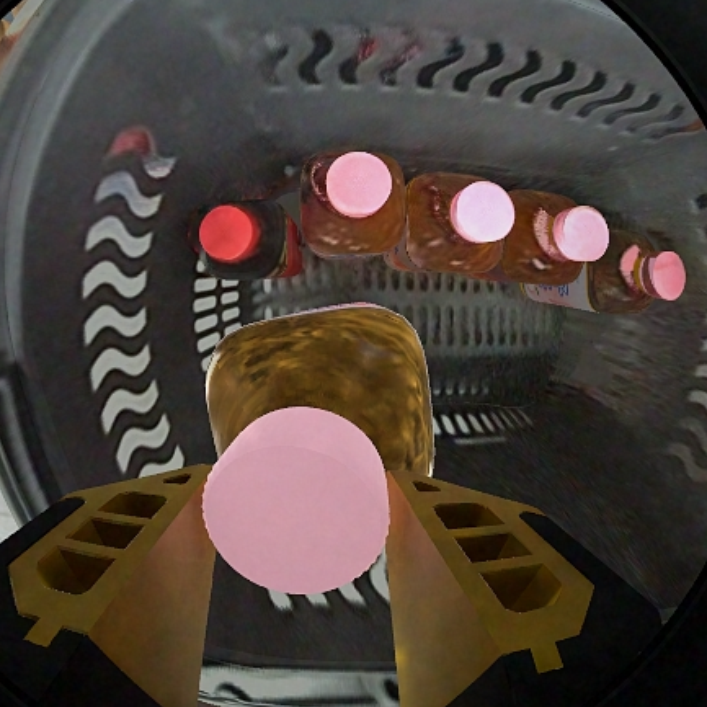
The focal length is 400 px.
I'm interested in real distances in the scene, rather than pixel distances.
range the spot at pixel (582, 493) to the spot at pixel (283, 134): 39.2 cm
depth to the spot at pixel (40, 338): 13.1 cm
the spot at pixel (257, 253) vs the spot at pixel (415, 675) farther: The spot at pixel (257, 253)
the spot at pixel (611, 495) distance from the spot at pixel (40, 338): 42.8 cm
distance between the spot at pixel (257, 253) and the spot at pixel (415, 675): 23.9 cm
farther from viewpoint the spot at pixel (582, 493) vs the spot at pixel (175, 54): The spot at pixel (582, 493)
